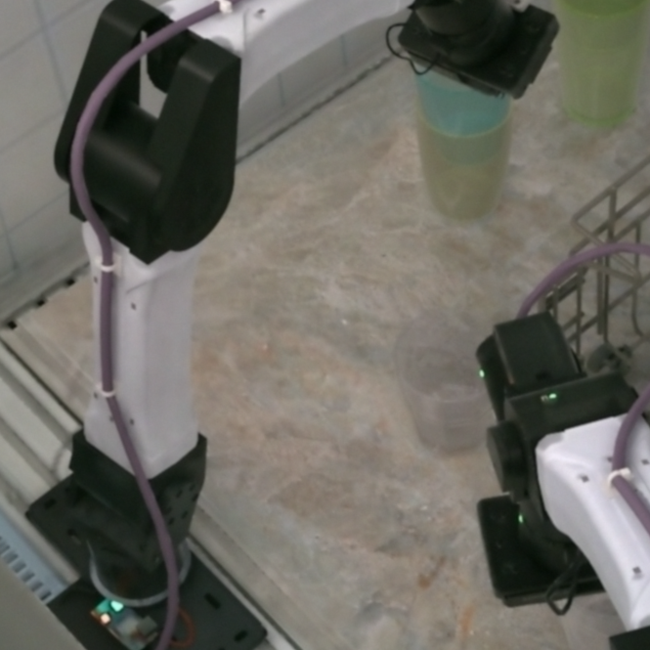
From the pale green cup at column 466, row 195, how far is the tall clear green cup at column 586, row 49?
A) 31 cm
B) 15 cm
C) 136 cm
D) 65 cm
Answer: B
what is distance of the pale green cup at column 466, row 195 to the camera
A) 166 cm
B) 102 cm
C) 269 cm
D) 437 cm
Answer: A
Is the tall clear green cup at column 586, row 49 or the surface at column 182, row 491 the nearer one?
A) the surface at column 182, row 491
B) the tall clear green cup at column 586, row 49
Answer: A
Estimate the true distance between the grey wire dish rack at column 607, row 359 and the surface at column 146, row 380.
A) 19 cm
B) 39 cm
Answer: B
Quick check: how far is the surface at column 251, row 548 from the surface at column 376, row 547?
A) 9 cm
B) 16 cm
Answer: A
